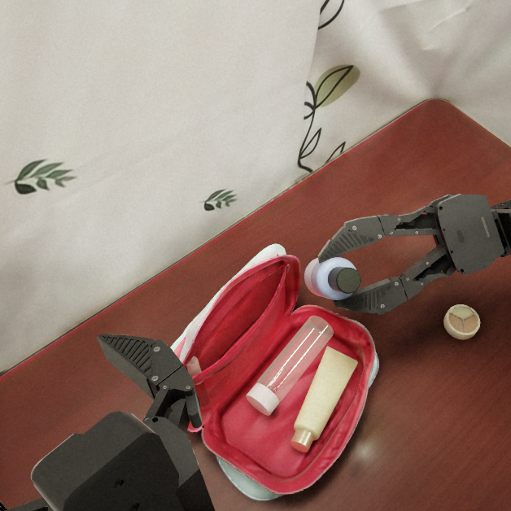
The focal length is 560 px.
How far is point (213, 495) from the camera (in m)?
0.607
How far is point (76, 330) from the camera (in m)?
0.698
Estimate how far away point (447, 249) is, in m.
0.580
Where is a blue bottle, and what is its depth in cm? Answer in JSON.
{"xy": [317, 274], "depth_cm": 58.2}
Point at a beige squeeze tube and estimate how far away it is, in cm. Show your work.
Pixel: (314, 403)
Edges: (310, 387), (337, 401)
Size in the image = sqrt((337 - 310)**2 + (401 - 387)**2) = 30 px
Real size ~ 3.6 cm
Distance from the camera = focal length * real size / size in the image = 560 * 3.6 / 30 = 67.2 cm
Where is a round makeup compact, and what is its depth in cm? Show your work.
Pixel: (455, 322)
Edges: (446, 314), (478, 330)
Size in the image = sqrt((478 - 446)**2 + (330 - 314)**2) = 36 px
Real size ~ 4.5 cm
Distance from the camera = focal length * real size / size in the image = 560 * 4.5 / 36 = 70.0 cm
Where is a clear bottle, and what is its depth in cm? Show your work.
Pixel: (299, 349)
Edges: (270, 389), (325, 320)
Size in the image = sqrt((325 - 270)**2 + (389 - 320)**2) = 88 px
Real size ~ 10.8 cm
Distance from the camera = focal length * real size / size in the image = 560 * 10.8 / 88 = 68.7 cm
